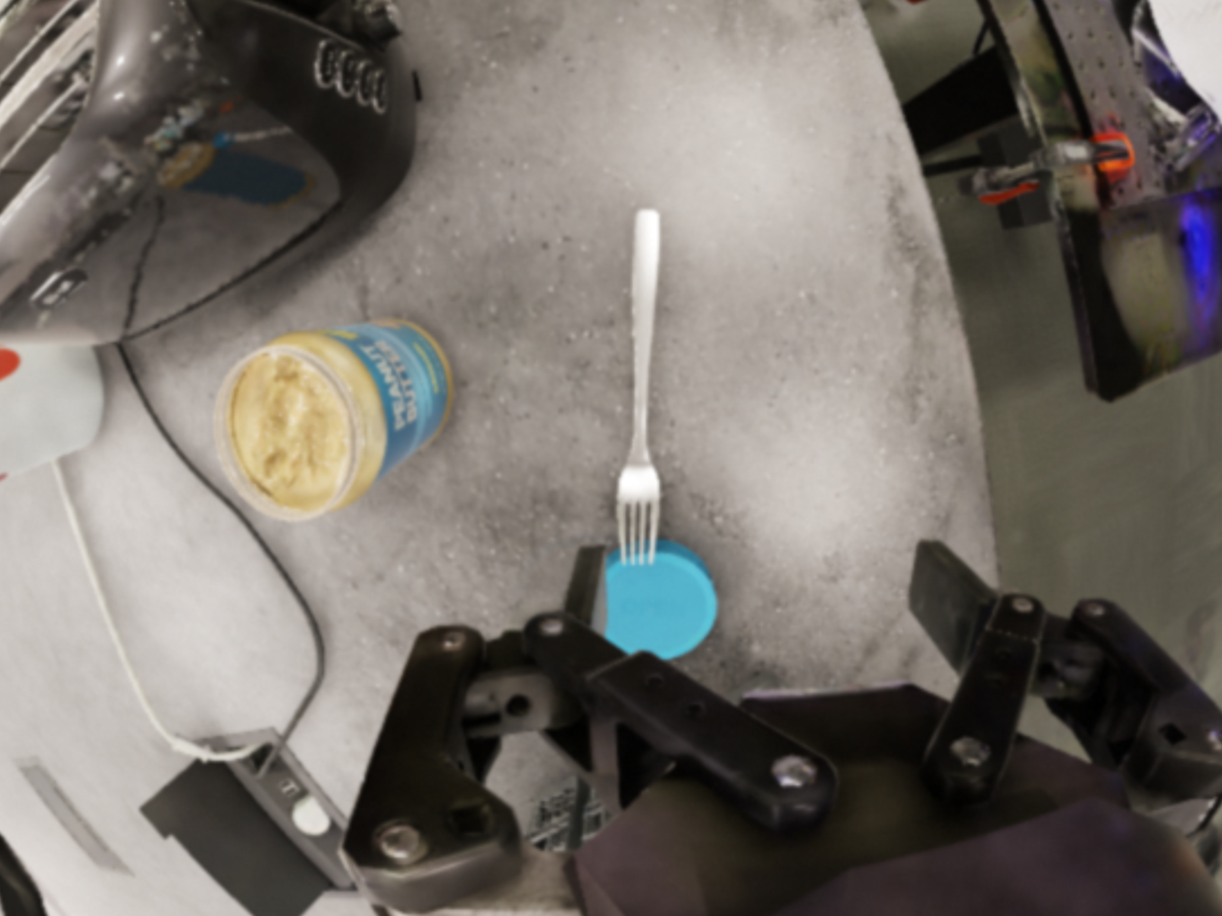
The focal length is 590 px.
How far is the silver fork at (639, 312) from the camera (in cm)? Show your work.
True span ≈ 15.5 cm
Endpoints: (638, 501), (640, 209)
Span in the image = sqrt((640 - 638)^2 + (501 - 209)^2) = 292 px
Distance from the camera = focal length * true span / span in the image = 590 * 15.5 / 292 = 31.3 cm
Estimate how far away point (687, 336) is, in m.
0.31
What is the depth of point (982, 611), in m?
0.12
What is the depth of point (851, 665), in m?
0.37
